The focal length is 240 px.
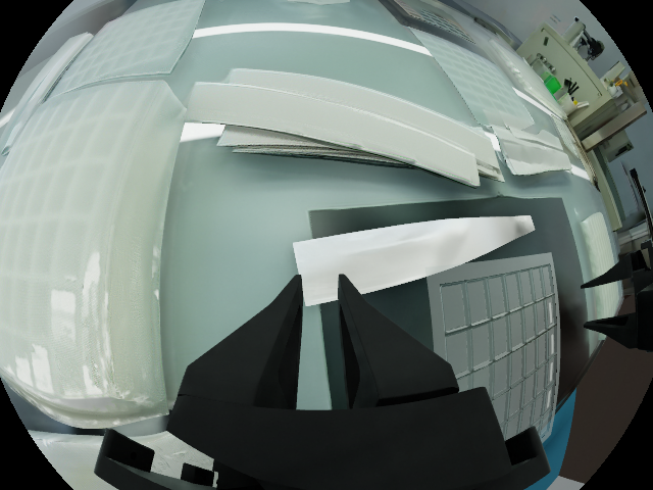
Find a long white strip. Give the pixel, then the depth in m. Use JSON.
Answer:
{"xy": [364, 260], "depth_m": 0.169}

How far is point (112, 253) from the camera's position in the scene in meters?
0.103

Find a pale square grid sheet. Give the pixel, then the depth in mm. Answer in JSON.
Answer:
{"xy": [152, 38], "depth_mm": 187}

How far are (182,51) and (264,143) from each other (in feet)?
0.638

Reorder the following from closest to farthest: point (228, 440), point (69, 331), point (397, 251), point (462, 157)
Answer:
1. point (228, 440)
2. point (69, 331)
3. point (397, 251)
4. point (462, 157)

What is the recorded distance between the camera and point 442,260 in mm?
184

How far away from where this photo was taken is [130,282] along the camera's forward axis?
0.375 feet

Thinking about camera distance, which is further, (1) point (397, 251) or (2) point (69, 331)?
(1) point (397, 251)

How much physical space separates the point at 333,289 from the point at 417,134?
0.160 m

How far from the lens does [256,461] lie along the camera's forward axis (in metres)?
0.031

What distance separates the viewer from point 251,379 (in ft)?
0.145

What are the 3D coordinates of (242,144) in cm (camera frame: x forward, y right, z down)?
(17.2, -6.6, -7.9)

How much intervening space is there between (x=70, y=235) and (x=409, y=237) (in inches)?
9.64

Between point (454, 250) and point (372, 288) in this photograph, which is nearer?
point (372, 288)

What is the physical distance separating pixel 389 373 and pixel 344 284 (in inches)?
2.21

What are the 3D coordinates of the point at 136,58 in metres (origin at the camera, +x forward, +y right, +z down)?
(0.172, -0.240, -0.235)

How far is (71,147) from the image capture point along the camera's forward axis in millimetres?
102

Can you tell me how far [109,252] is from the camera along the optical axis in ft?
0.333

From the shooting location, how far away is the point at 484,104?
284mm
